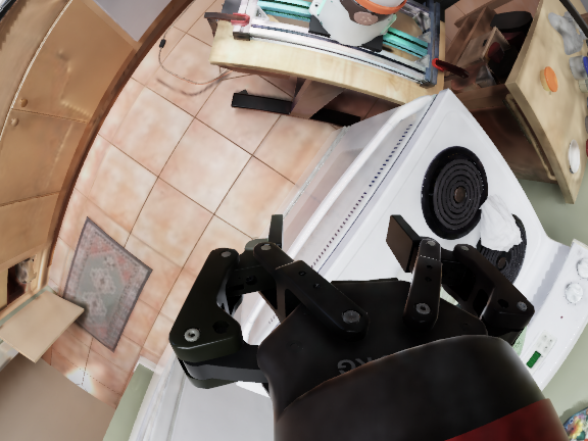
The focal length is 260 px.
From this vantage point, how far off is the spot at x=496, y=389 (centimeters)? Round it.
About 3cm from the camera.
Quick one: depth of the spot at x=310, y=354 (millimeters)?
Roughly 70mm from the viewpoint.
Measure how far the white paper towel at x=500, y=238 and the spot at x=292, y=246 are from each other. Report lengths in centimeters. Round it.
Estimated: 46cm.
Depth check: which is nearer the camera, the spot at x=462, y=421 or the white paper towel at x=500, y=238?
The spot at x=462, y=421 is in front.
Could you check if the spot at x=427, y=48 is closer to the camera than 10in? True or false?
False.
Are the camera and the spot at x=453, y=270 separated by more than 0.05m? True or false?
True.
